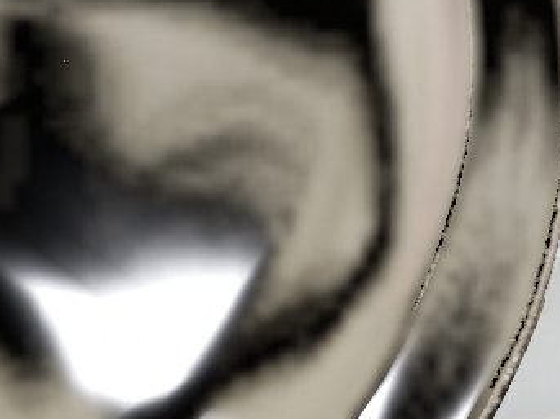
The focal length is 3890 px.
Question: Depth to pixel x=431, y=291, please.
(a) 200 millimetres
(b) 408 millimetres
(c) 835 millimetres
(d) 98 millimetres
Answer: (b) 408 millimetres

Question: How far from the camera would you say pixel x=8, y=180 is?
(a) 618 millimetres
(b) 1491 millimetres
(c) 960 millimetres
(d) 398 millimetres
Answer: (d) 398 millimetres

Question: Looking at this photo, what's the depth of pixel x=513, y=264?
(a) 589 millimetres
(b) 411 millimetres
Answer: (b) 411 millimetres

